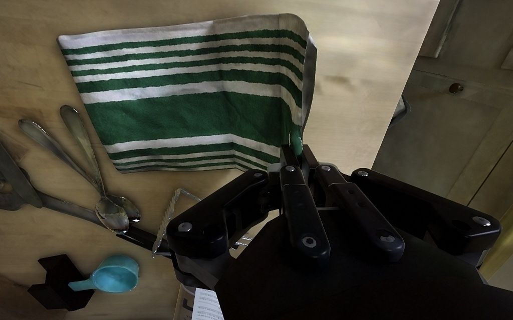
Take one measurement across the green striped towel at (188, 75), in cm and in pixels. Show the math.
Physical span ~ 17.8 cm
Endpoints: (185, 24), (195, 171)
Apparent span = sqrt((195 - 185)**2 + (171 - 24)**2) = 147 px
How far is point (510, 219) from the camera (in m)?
0.481
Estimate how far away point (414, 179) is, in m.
0.764
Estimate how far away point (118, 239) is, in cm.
38.0
